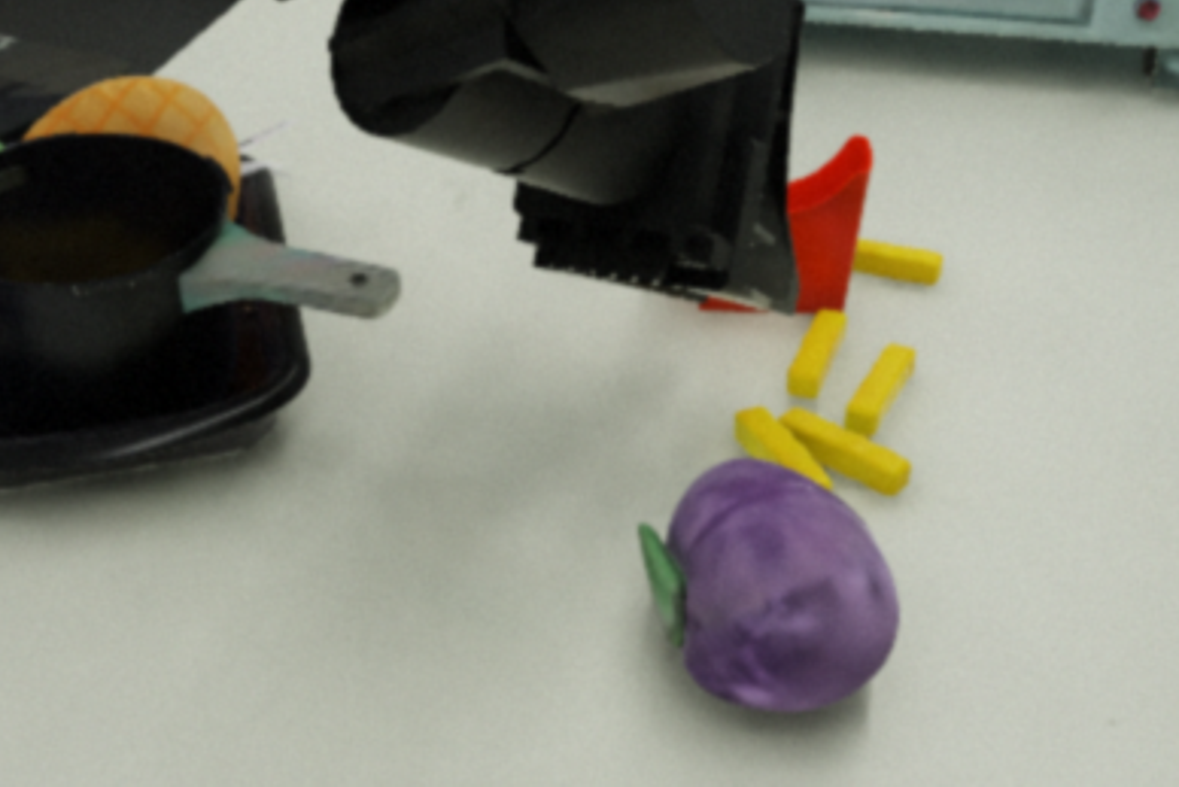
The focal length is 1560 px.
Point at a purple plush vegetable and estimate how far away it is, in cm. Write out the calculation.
Position in the image: (806, 578)
Opposite edges: (696, 477), (843, 698)
Size in the image = sqrt((843 - 696)^2 + (698 - 477)^2) = 265 px
Actual size: about 7.8 cm
Distance from the camera = focal length * actual size / size in the image = 1560 * 7.8 / 265 = 45.9 cm
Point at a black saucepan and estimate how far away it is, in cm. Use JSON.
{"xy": [98, 262], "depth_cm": 65.5}
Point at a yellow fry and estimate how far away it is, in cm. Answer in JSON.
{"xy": [818, 363], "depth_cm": 59.8}
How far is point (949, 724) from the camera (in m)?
0.454
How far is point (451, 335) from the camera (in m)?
0.654
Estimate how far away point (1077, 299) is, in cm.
65.0
